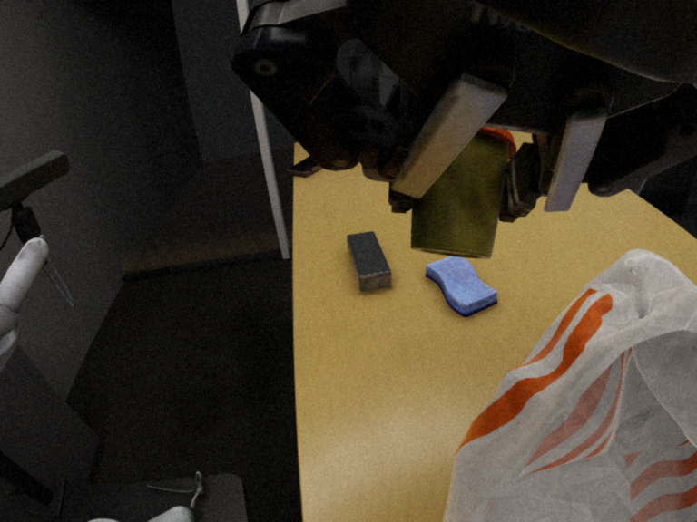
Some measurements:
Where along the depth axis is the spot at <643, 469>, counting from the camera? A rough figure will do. Approx. 25 cm
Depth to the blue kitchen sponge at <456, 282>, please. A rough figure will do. Approx. 52 cm
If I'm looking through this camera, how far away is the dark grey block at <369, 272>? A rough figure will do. Approx. 54 cm
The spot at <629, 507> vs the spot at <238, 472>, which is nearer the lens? The spot at <629, 507>
